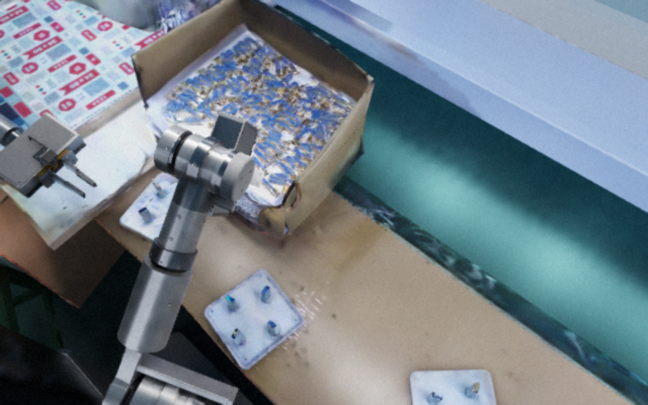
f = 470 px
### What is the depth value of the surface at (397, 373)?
850 mm.

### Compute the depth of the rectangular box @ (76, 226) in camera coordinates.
991 mm.

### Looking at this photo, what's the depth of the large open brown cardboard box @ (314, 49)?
988 mm.

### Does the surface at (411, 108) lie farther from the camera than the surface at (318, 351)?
Yes.

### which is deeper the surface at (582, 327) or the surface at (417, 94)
The surface at (417, 94).

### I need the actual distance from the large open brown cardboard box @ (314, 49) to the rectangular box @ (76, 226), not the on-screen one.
631 mm.

